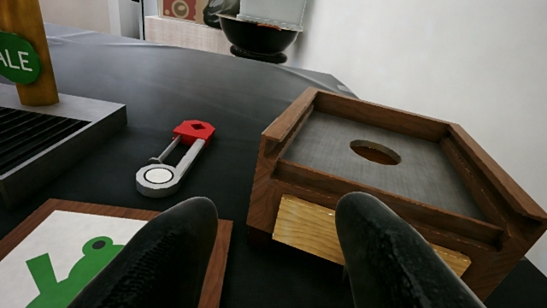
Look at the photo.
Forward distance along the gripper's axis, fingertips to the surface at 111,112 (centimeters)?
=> 20.4 cm
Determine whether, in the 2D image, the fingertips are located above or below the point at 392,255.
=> above
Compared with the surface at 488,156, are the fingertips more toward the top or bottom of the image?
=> bottom
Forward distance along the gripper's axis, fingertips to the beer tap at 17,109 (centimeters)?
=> 17.6 cm
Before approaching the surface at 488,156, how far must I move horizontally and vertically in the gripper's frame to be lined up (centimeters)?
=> right 14.6 cm, down 2.0 cm
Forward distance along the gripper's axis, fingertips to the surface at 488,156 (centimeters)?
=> 9.3 cm
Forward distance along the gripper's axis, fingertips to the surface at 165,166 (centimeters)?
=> 14.2 cm
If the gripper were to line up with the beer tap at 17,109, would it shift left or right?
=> left
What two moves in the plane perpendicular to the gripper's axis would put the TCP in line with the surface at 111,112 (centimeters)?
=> left 17.2 cm, down 1.6 cm
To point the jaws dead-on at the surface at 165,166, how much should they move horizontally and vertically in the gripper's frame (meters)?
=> left 0.097 m, down 0.049 m
